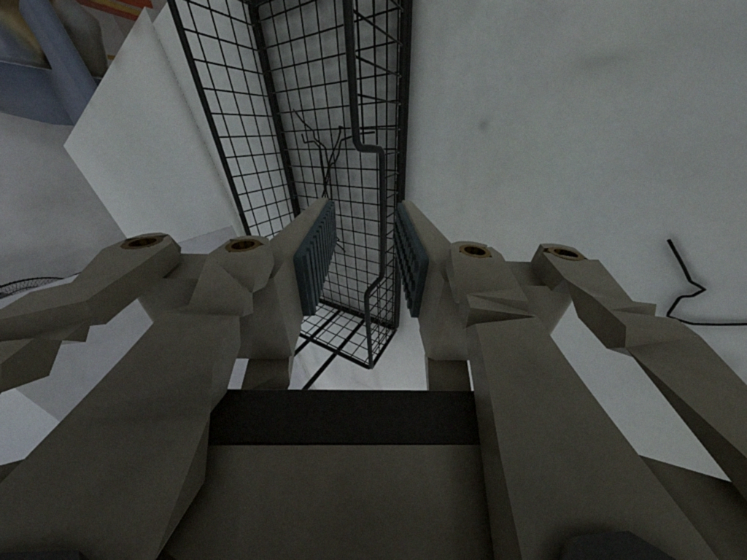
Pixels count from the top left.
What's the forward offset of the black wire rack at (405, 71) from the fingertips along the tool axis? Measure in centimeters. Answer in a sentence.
Looking down the gripper's axis, the fingertips are behind the black wire rack at (405, 71) by 7.1 cm.
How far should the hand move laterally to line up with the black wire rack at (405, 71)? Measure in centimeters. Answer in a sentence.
Taken left-right from the claw, the black wire rack at (405, 71) is located 2.3 cm right.
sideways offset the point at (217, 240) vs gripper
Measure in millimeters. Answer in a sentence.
For the fingers to line up with the point at (217, 240), the hand should shift 184 mm left.
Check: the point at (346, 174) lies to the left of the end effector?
yes
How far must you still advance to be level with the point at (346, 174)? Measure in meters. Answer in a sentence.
Projected onto the approach axis, the distance from the fingertips to the point at (346, 174) comes to 0.099 m.
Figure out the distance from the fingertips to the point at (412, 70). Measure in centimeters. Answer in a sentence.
The separation between the fingertips and the point at (412, 70) measures 10.1 cm.
